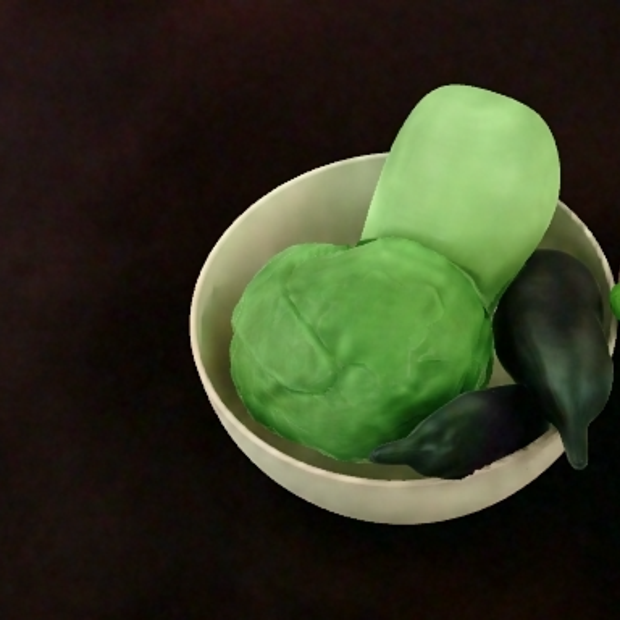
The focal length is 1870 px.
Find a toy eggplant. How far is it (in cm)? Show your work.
Location: (562, 289)
Endpoints: (504, 368), (608, 351)
Size in the image = √((608 - 504)² + (368 - 351)²) = 105 px
Physical size ≈ 4.0 cm
Distance from the camera = focal length · physical size / size in the image = 1870 · 4.0 / 105 = 71.2 cm
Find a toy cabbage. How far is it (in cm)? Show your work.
Location: (310, 352)
Endpoints: (248, 411), (455, 268)
Size in the image = √((455 - 248)² + (411 - 268)²) = 252 px
Physical size ≈ 9.7 cm
Distance from the camera = focal length · physical size / size in the image = 1870 · 9.7 / 252 = 72.0 cm
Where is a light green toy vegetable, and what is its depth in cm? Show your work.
Location: (504, 173)
Endpoints: (390, 149), (545, 230)
Size in the image = √((545 - 390)² + (230 - 149)²) = 175 px
Physical size ≈ 6.9 cm
Distance from the camera = focal length · physical size / size in the image = 1870 · 6.9 / 175 = 73.7 cm
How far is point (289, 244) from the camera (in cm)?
80.3
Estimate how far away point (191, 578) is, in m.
0.75
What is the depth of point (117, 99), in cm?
92.6
